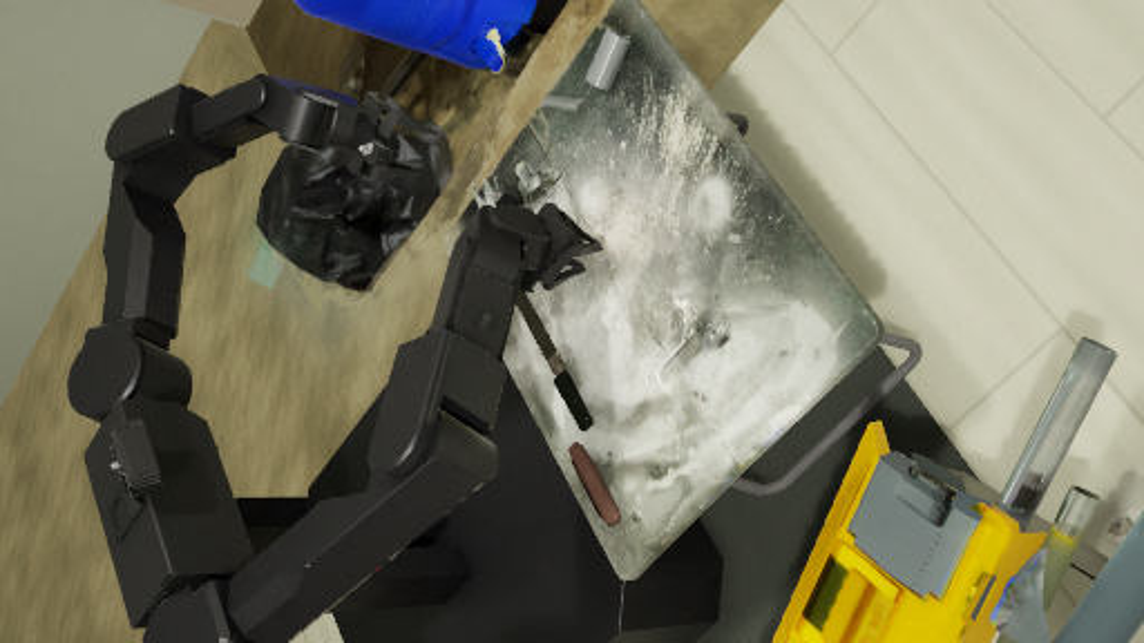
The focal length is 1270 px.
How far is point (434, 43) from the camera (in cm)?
195.4
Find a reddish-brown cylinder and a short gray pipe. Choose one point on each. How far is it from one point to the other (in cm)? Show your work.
Reddish-brown cylinder: pixel (611, 514), depth: about 160.1 cm
Short gray pipe: pixel (1060, 539), depth: about 133.9 cm
Offset in the image plane: about 46.6 cm
Depth offset = 160.1 - 133.9 = 26.2 cm
Total distance = sqrt(offset in the image plane^2 + depth offset^2) = sqrt(46.6^2 + 26.2^2) = 53.5 cm
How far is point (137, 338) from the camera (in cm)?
162.6
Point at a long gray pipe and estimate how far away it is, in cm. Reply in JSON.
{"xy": [1064, 416], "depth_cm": 134.3}
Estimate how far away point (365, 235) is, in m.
2.16
